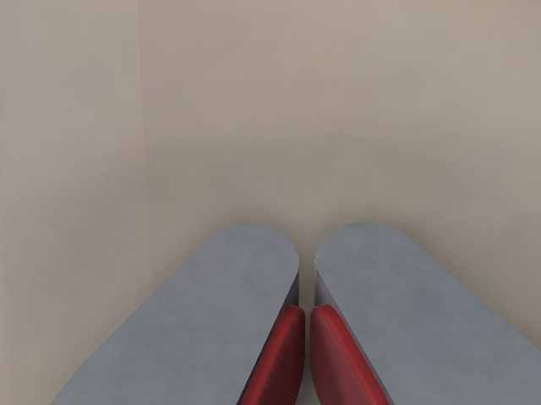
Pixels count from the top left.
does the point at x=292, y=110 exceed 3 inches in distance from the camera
Yes
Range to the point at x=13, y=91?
The depth is 154 millimetres.
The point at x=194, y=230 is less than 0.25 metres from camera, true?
Yes
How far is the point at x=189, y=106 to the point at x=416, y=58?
Around 57 millimetres, point to point.
